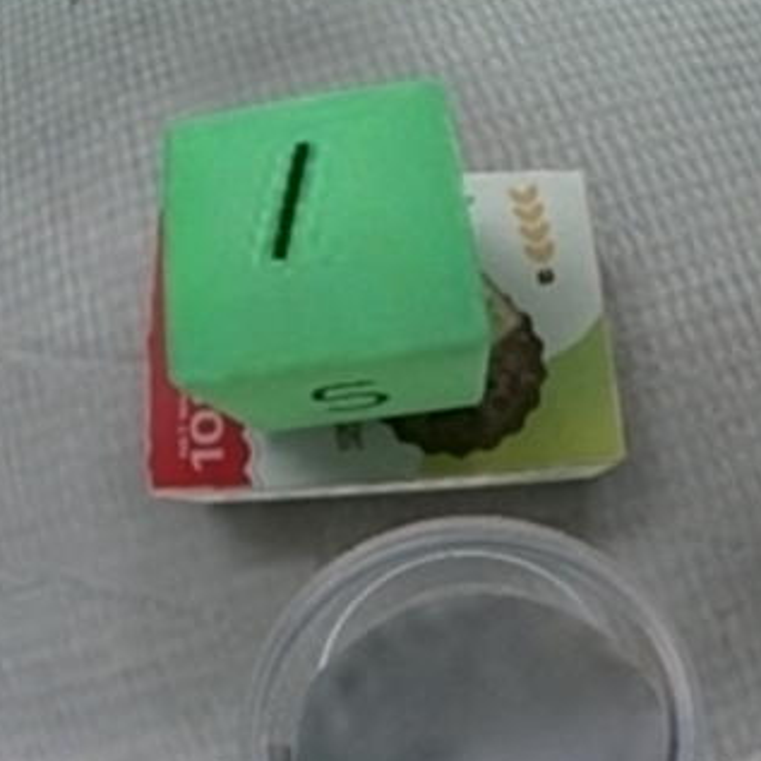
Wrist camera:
(1) Looking at the picture, what's the actual width of the green cube?
a: 11 cm
b: 5 cm
c: 16 cm
d: 7 cm
Solution: d
